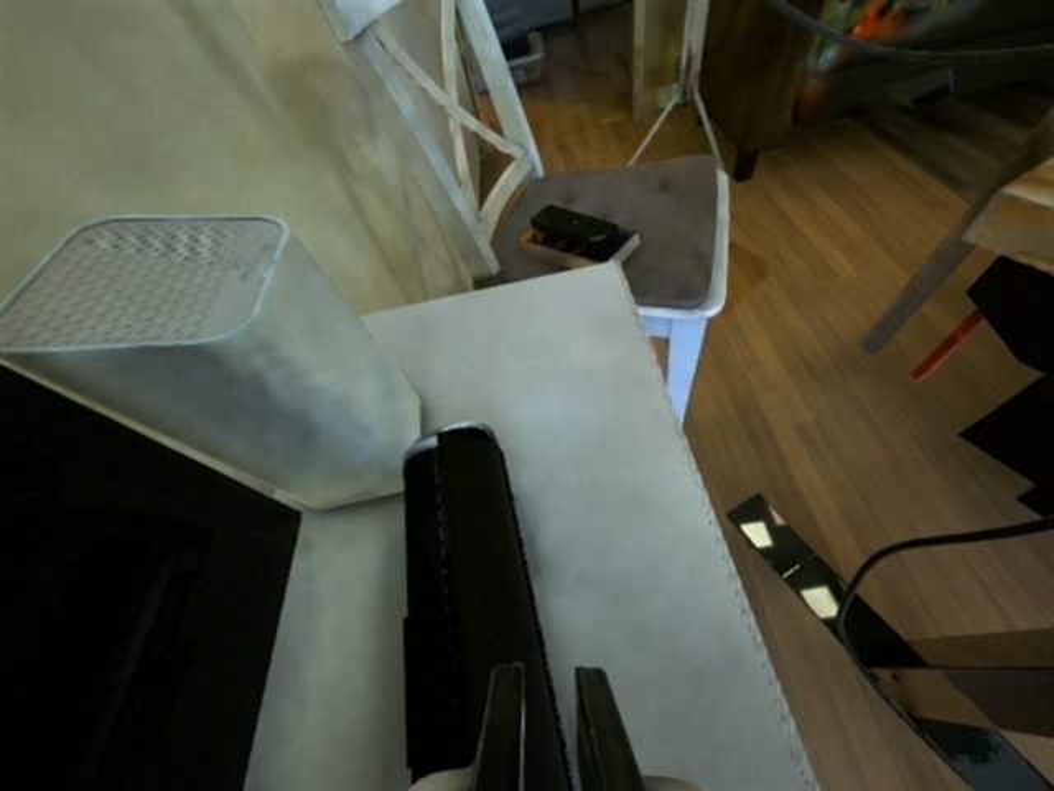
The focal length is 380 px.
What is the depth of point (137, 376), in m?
0.17
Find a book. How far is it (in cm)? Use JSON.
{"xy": [555, 254], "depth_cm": 66.9}
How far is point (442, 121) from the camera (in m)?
1.36
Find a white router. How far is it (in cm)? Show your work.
Location: (298, 369)
Endpoints: (180, 443), (284, 222)
Span in pixels = sqrt((284 - 180)^2 + (443 - 222)^2) = 244 px
True span: about 13.6 cm
Distance from the camera = focal length * true span / span in pixels = 380 * 13.6 / 244 = 21.2 cm
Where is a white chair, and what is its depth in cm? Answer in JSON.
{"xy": [448, 198], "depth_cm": 58.6}
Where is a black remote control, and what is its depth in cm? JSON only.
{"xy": [554, 216], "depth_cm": 67.0}
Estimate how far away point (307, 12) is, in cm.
59.2
